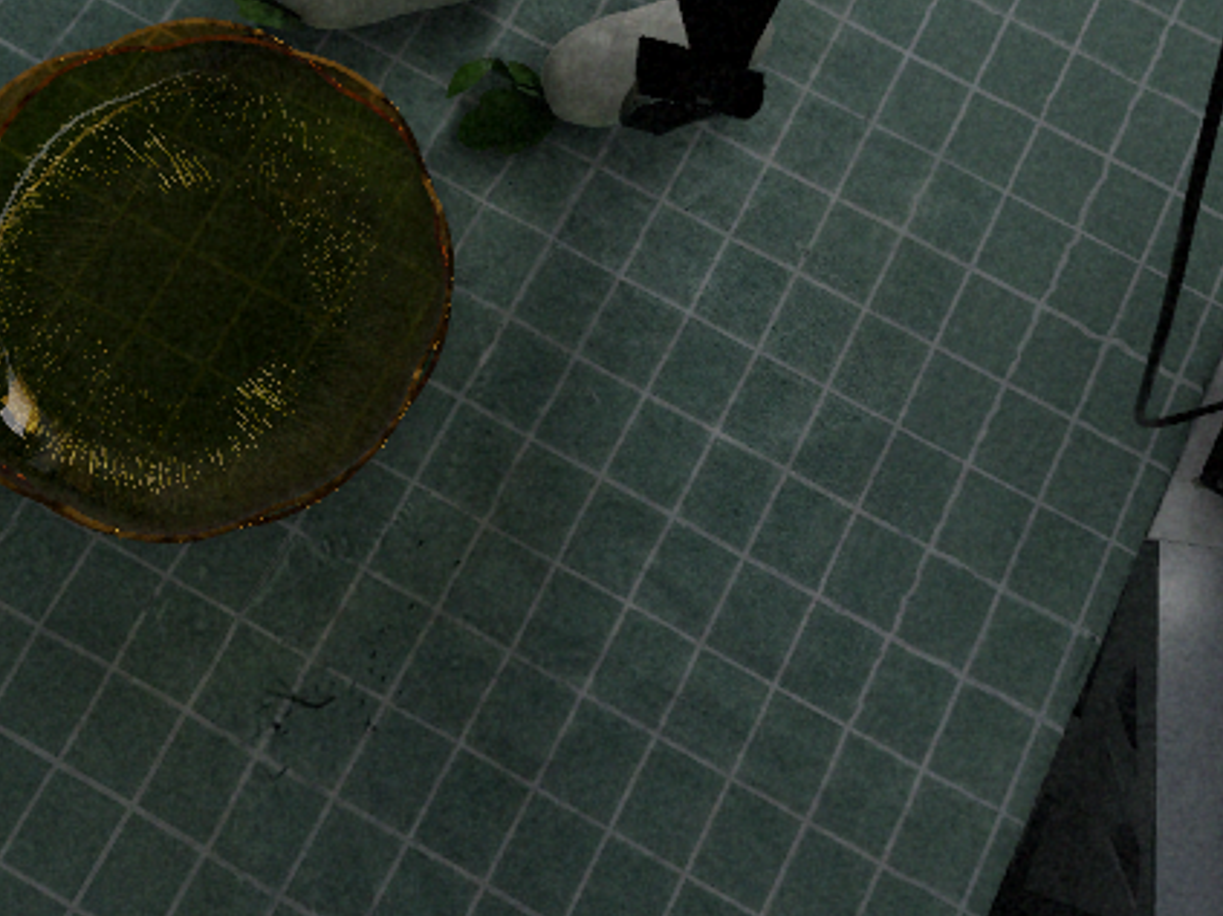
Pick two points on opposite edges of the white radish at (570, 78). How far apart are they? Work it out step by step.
Physical span ~ 4.4 cm
Opposite edges: (558, 41), (585, 123)
Span in pixels = sqrt((585 - 558)**2 + (123 - 41)**2) = 86 px
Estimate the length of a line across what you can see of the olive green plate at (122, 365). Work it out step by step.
Physical span ~ 24.2 cm
Opposite edges: (103, 46), (260, 517)
Span in pixels = sqrt((260 - 103)**2 + (517 - 46)**2) = 496 px
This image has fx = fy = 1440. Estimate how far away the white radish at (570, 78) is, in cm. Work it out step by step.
Depth = focal length * physical span / span in pixels = 1440 * 4.4 / 86 = 73.7 cm
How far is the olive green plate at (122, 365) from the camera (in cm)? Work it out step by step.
Depth = focal length * physical span / span in pixels = 1440 * 24.2 / 496 = 70.3 cm
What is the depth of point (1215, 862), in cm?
70.1
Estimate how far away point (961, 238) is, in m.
0.751
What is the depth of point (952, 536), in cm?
70.8
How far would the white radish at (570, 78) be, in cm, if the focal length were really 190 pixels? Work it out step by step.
Depth = focal length * physical span / span in pixels = 190 * 4.4 / 86 = 9.7 cm
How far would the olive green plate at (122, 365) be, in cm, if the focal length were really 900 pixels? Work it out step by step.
Depth = focal length * physical span / span in pixels = 900 * 24.2 / 496 = 43.9 cm
